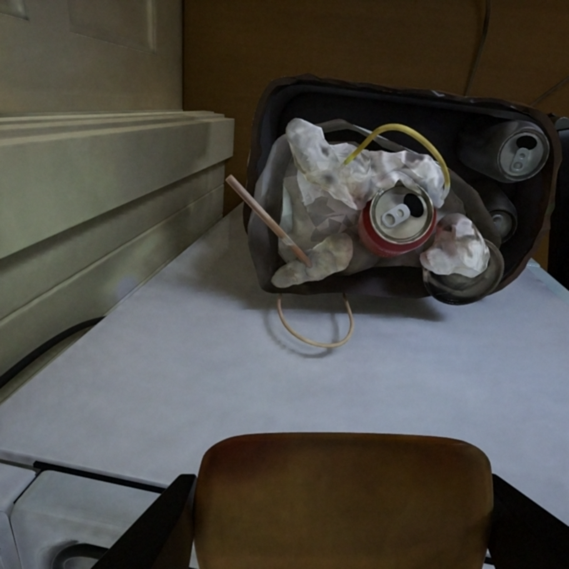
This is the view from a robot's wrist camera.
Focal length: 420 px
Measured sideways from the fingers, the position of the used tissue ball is fifteen centimetres right.
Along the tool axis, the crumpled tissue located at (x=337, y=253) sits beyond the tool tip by thirty centimetres.
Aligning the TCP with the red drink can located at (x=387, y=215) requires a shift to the right.
